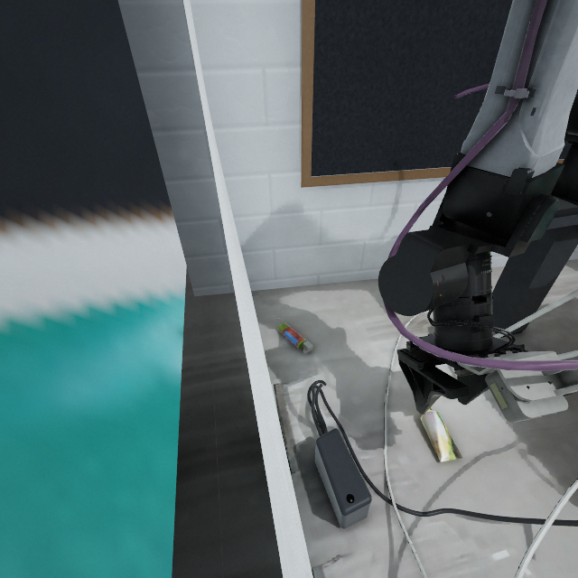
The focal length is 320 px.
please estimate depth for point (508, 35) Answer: 22.3 cm
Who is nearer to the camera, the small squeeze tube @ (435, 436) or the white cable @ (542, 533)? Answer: the white cable
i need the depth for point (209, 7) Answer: 41.3 cm
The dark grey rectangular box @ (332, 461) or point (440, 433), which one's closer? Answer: the dark grey rectangular box @ (332, 461)
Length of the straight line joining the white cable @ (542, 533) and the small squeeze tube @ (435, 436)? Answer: 17.5 cm
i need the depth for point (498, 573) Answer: 31.7 cm
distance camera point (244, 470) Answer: 39.7 cm
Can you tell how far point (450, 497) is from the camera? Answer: 37.1 cm
